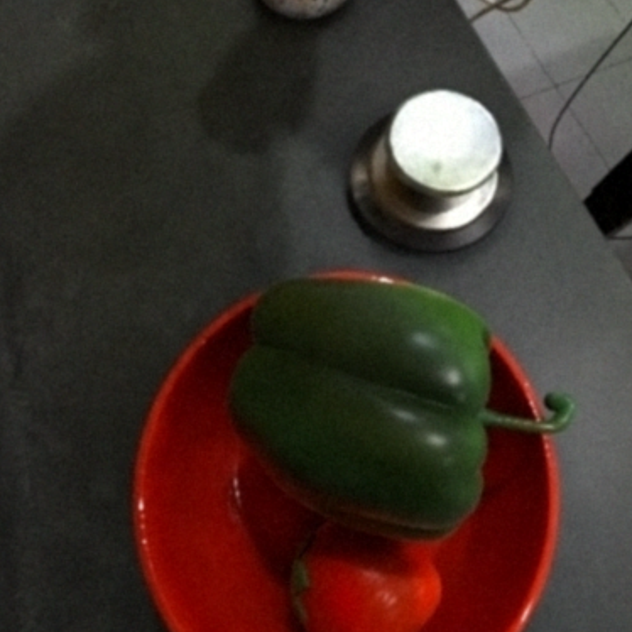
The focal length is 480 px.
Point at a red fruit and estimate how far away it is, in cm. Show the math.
Location: (347, 585)
Edges: (290, 580), (428, 617)
Apparent size = √((428 − 290)² + (617 − 580)²) = 143 px
True size ≈ 4.6 cm
Distance from the camera = focal length × true size ÷ apparent size = 480 × 4.6 ÷ 143 = 15.4 cm
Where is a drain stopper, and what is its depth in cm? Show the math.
Location: (453, 179)
Edges: (407, 98), (452, 251)
Apparent size = √((452 − 407)² + (251 − 98)²) = 159 px
True size ≈ 7.3 cm
Distance from the camera = focal length × true size ÷ apparent size = 480 × 7.3 ÷ 159 = 22.0 cm
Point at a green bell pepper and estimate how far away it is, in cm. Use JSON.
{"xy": [345, 424], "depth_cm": 12.6}
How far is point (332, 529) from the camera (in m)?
0.162
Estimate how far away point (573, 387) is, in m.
0.221
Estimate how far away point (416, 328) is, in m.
0.134
